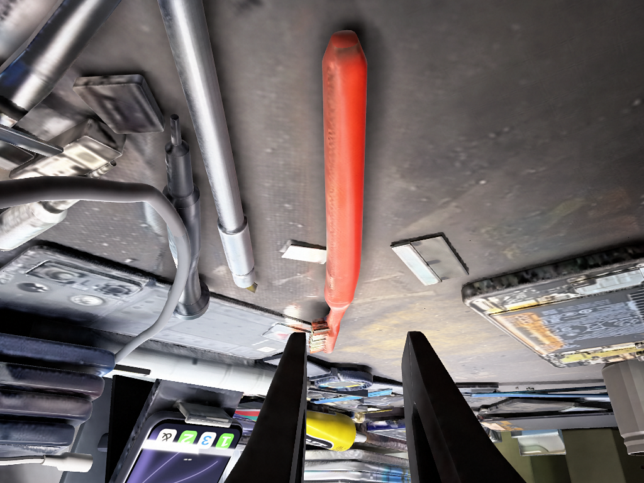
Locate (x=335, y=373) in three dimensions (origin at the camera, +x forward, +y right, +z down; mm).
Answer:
(330, 9, 91)

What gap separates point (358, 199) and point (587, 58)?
62 millimetres

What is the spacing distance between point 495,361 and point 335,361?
0.112 metres

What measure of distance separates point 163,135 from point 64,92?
0.94 inches

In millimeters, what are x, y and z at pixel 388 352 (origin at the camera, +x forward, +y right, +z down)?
(310, 43, 72)

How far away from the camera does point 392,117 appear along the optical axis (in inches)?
4.62

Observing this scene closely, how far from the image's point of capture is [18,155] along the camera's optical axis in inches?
4.79

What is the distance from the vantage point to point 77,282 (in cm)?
19.4

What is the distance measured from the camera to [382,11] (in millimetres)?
91

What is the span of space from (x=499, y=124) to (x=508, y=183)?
1.12 inches

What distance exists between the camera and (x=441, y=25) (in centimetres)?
9.4

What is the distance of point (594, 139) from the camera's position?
0.125m

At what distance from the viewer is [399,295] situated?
0.221 m

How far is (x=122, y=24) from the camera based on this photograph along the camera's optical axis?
94mm

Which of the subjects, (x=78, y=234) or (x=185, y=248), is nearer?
(x=185, y=248)

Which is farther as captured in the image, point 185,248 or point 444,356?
point 444,356

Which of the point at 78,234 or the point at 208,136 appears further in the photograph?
the point at 78,234
